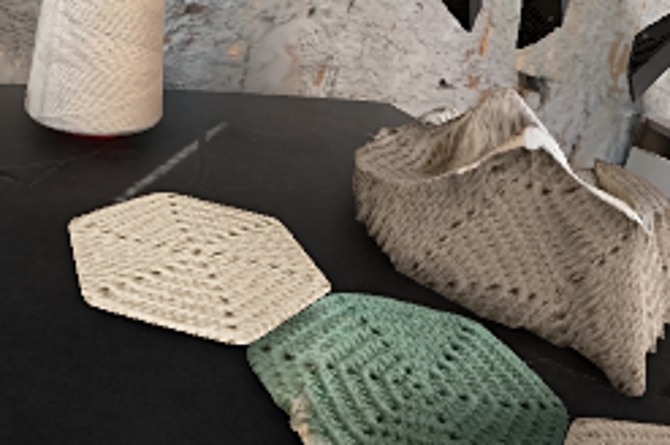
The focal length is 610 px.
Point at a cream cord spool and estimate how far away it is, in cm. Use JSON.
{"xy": [88, 44], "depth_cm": 45.6}
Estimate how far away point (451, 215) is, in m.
0.398
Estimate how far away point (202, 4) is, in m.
0.685
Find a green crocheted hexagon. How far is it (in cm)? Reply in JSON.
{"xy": [391, 411], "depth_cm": 27.4}
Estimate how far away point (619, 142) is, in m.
1.265
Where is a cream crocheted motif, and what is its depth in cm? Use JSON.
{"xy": [226, 280], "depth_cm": 35.1}
